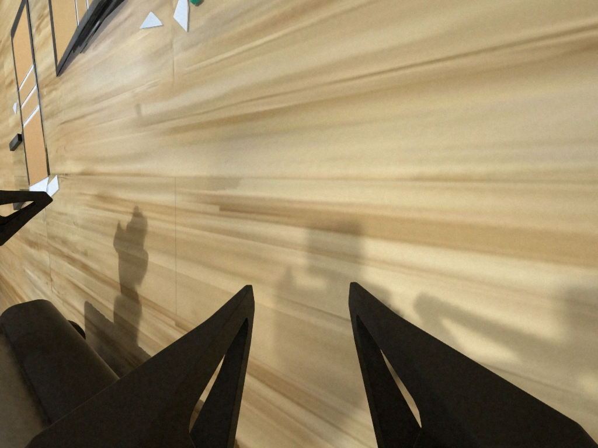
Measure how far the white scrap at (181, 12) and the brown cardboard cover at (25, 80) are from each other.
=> Around 753 mm
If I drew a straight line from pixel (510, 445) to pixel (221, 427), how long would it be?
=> Around 79 mm
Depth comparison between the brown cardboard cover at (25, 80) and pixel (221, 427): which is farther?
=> The brown cardboard cover at (25, 80)
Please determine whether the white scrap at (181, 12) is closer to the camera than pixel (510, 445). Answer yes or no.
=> No
